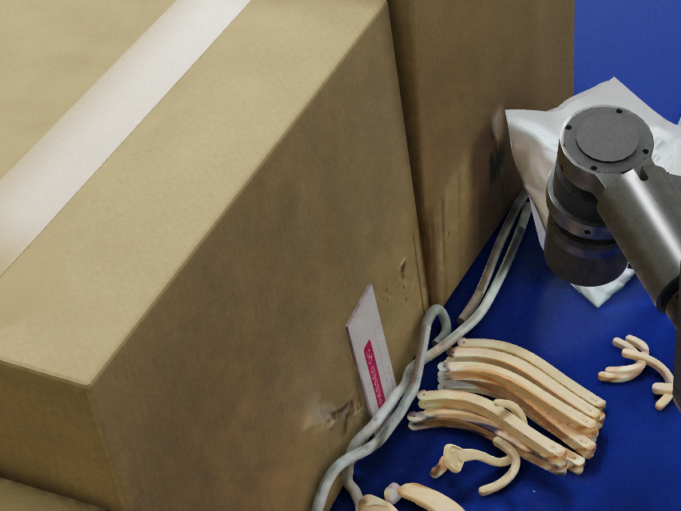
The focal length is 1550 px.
Compute the depth of the beige bar near (582, 443) in camera coordinates. Answer in cm. Use a full sentence.
Answer: The z-distance from the camera to the beige bar near (582, 443) is 110.7 cm.
depth of the light grey cable near (324, 492)
Answer in cm. Use a full sentence.
Answer: From the viewpoint of this photo, the light grey cable near (324, 492) is 105.0 cm away.
what depth is pixel (24, 95) at
Answer in cm. Tell me briefly.
Answer: Along the camera's viewing axis, pixel (24, 95) is 97.7 cm out.
Which one is deeper in the image, pixel (284, 505) or pixel (496, 207)? Use a full sentence.
Answer: Comparing how far pixel (496, 207) and pixel (284, 505) are from the camera, the farther is pixel (496, 207).
Work out whether pixel (27, 425) or pixel (332, 481) is the more distant one. Use a full sentence.
Answer: Of pixel (27, 425) and pixel (332, 481), the one sitting further away is pixel (332, 481).
Under 70 cm from the camera, pixel (199, 13)?
Answer: No
Estimate how far from the lens pixel (88, 70) is. Answer in cm. Tell me briefly.
Answer: The scene depth at pixel (88, 70) is 99.9 cm.
